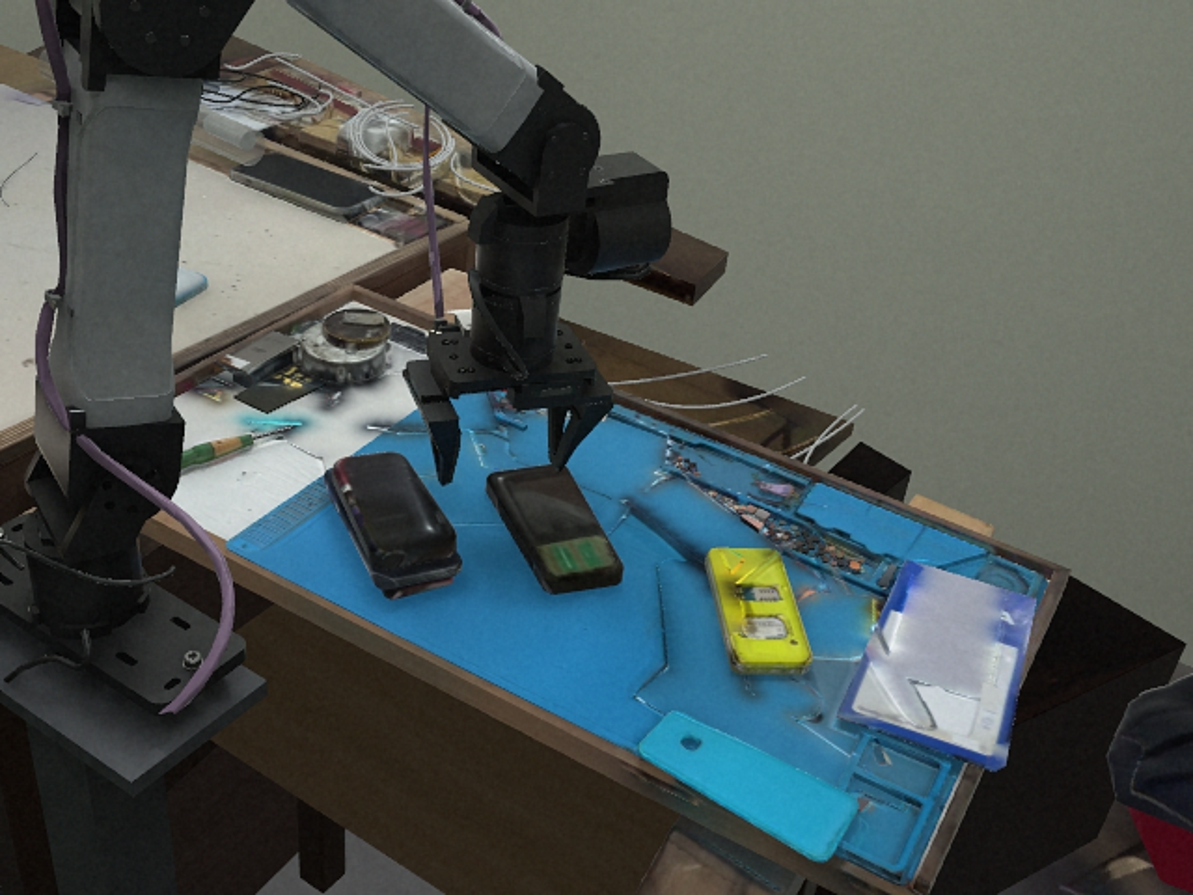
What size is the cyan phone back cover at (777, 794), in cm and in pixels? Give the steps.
Physical span ≈ 13.1 cm
Opposite edges: (658, 723), (844, 835)
Span in the image = √((844 - 658)² + (835 - 723)²) = 217 px
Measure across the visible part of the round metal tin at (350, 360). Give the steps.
Physical span ≈ 7.1 cm
Opposite edges: (300, 344), (381, 370)
Span in the image = √((381 - 300)² + (370 - 344)²) = 85 px
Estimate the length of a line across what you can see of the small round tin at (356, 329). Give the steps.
Physical span ≈ 5.6 cm
Opposite edges: (322, 329), (389, 329)
Span in the image = 389 - 322 = 67 px
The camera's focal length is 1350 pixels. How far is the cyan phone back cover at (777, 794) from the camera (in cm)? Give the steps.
Depth = focal length · physical span / span in the image = 1350 · 13.1 / 217 = 81.5 cm
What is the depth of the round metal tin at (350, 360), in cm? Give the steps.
Depth = focal length · physical span / span in the image = 1350 · 7.1 / 85 = 112.8 cm
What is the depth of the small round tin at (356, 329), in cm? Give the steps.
Depth = focal length · physical span / span in the image = 1350 · 5.6 / 67 = 112.8 cm
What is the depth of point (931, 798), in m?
0.805
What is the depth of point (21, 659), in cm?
81.1
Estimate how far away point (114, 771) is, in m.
0.748
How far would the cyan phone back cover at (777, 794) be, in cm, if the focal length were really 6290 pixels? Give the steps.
Depth = focal length · physical span / span in the image = 6290 · 13.1 / 217 = 379.7 cm
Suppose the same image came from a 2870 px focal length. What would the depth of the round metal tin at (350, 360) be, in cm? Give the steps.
Depth = focal length · physical span / span in the image = 2870 · 7.1 / 85 = 239.7 cm
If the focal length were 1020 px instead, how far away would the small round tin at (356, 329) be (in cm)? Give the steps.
Depth = focal length · physical span / span in the image = 1020 · 5.6 / 67 = 85.3 cm
